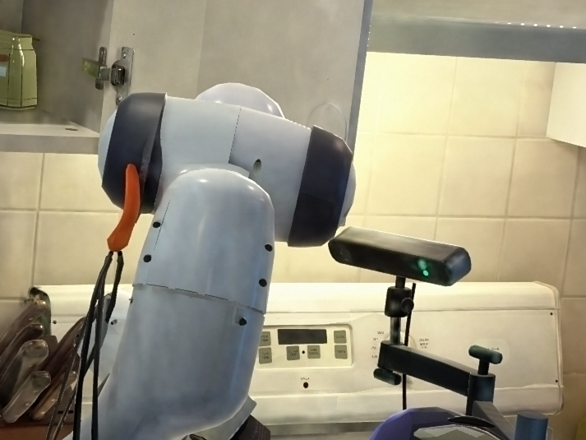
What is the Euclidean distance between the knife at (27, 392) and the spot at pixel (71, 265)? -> about 0.39 metres
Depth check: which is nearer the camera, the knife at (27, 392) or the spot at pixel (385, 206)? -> the knife at (27, 392)
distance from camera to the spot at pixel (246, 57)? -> about 2.35 metres
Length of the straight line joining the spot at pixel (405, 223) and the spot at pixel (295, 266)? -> about 0.17 metres
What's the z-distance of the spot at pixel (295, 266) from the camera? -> about 3.02 metres
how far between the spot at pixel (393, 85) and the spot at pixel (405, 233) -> about 0.20 metres
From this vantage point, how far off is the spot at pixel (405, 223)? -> about 3.09 metres
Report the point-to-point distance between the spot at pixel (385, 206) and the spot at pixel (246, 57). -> about 0.75 metres
